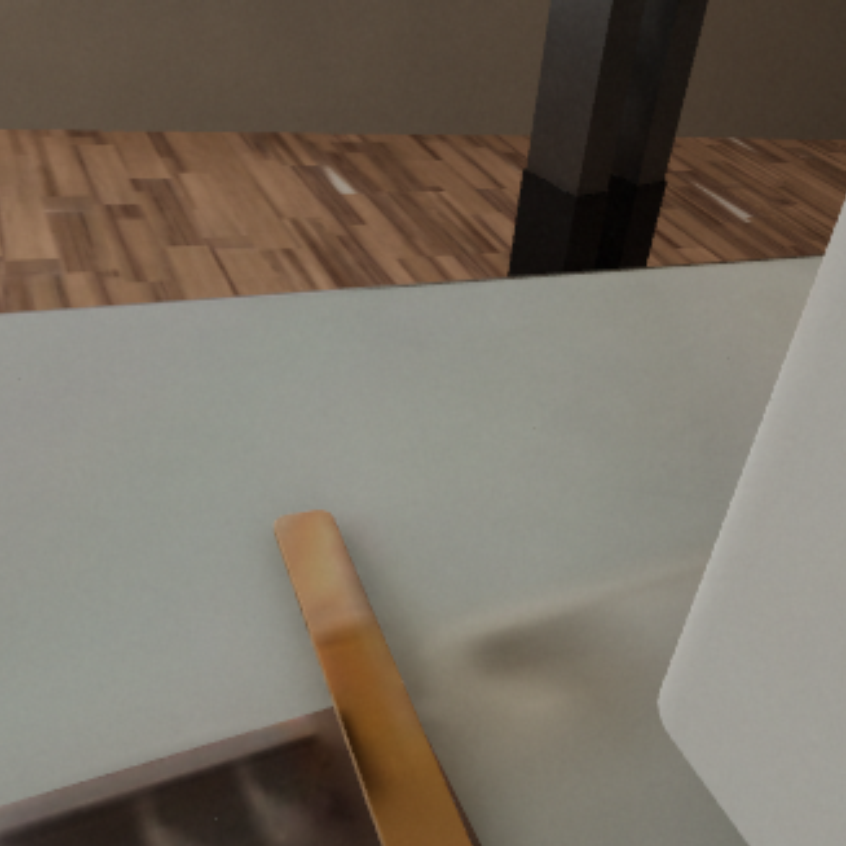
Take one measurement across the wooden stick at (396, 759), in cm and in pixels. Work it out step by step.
Actual span ≈ 1.2 cm
Edge pixels: (357, 774), (430, 747)
Span in the image = √((430 − 357)² + (774 − 747)²) = 78 px
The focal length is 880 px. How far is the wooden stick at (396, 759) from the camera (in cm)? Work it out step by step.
Depth = focal length × actual span ÷ span in the image = 880 × 1.2 ÷ 78 = 13.5 cm
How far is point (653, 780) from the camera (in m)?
0.142
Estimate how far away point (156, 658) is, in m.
0.144
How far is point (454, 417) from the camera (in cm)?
21.2
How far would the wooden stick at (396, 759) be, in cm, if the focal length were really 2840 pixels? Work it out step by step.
Depth = focal length × actual span ÷ span in the image = 2840 × 1.2 ÷ 78 = 43.7 cm
